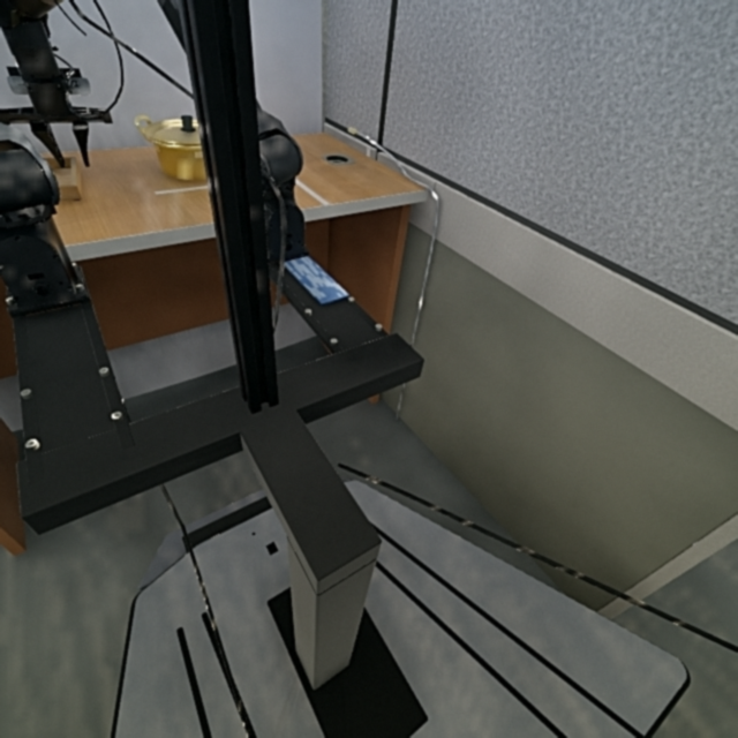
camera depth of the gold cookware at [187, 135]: 81.0 cm
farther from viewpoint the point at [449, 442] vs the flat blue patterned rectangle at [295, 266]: the point at [449, 442]
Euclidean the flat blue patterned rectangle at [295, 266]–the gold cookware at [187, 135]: 42.0 cm
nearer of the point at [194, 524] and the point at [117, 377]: the point at [194, 524]
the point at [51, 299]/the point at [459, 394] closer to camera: the point at [51, 299]
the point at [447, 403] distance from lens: 116.4 cm
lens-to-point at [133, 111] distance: 90.8 cm
